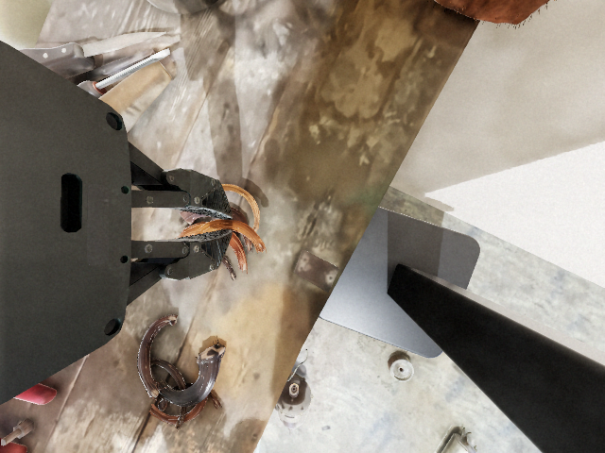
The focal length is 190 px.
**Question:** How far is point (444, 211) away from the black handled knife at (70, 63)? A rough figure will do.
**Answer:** 145 cm

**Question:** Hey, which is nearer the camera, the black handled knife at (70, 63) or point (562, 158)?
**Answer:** The black handled knife at (70, 63)

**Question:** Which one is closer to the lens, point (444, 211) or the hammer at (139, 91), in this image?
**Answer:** The hammer at (139, 91)

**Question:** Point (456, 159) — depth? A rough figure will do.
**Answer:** 64 cm

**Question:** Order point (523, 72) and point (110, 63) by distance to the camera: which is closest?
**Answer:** Point (110, 63)

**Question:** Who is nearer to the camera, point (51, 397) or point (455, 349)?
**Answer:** Point (51, 397)

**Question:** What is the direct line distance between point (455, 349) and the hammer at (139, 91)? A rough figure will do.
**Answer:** 73 cm

